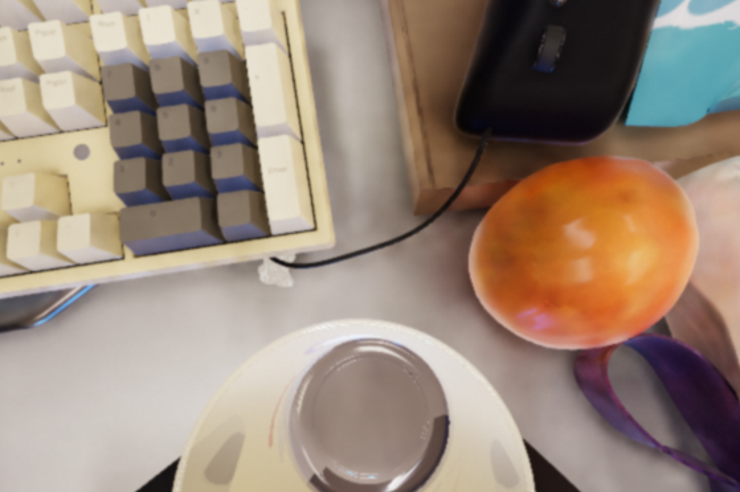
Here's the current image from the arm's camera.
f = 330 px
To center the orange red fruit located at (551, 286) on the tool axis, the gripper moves 6 cm right and 4 cm up.
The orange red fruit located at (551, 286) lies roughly 8 cm from the fingertips.
